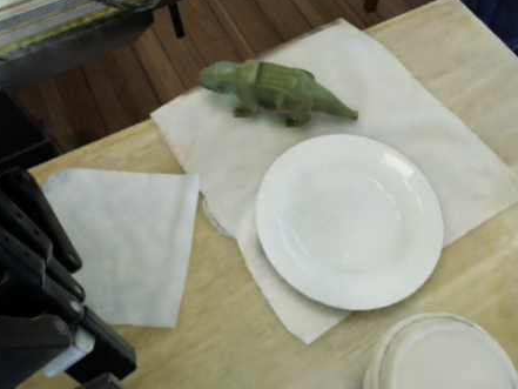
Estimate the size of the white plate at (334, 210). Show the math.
Physical size ≈ 17.1 cm
Edge pixels: (256, 222), (442, 222)
Size in the image = 442 − 256 = 186 px
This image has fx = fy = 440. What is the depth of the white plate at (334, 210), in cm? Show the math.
Depth = focal length × physical size ÷ size in the image = 440 × 17.1 ÷ 186 = 40.5 cm
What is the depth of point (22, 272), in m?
0.157
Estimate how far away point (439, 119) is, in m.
0.480
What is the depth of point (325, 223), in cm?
41.4
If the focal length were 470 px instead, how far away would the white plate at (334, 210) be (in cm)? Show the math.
Depth = focal length × physical size ÷ size in the image = 470 × 17.1 ÷ 186 = 43.2 cm
